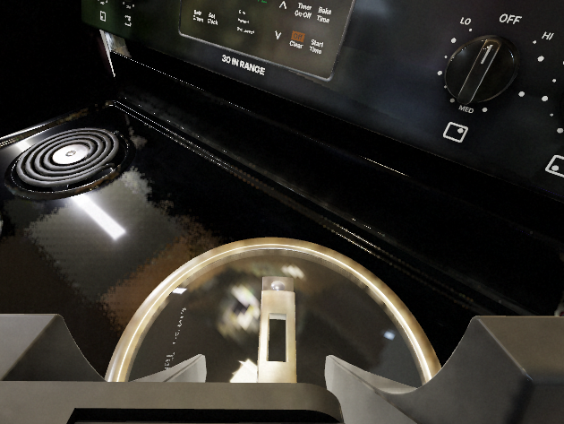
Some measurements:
**Question:** What's the planar correction from the current tool axis to the stove knob @ (499, 60)?
**Answer:** 16.4 centimeters to the right and 12.2 centimeters up

**Question:** Pixel (64, 241), left or right of the fingertips, and how much?
**Answer:** 24.4 centimeters to the left

**Question:** What is the Euclidean distance from the gripper fingertips to pixel (484, 229)?
**Answer:** 27.4 centimeters

**Question:** how far ahead of the gripper tips is the stove knob @ (499, 60) along its axis
**Answer:** 14.0 centimeters

**Question:** Along the tool's pointing axis, how far past the tip is pixel (64, 241)?
**Answer:** 23.6 centimeters

**Question:** How far is pixel (539, 278) from where the fingertips are?
**Answer:** 30.0 centimeters

